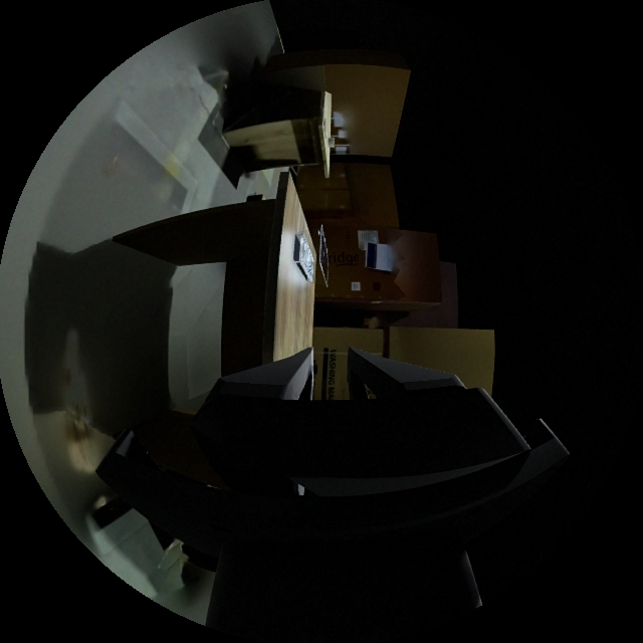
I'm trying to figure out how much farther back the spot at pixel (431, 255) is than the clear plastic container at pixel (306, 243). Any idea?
That's about 959 mm.

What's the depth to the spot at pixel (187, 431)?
The spot at pixel (187, 431) sits about 788 mm away.

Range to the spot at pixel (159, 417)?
The spot at pixel (159, 417) sits about 847 mm away.

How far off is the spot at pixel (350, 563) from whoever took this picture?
Close to 18 mm.

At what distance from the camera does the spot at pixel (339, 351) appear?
It's about 1541 mm away.

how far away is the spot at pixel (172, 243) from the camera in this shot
I'd say 718 mm.

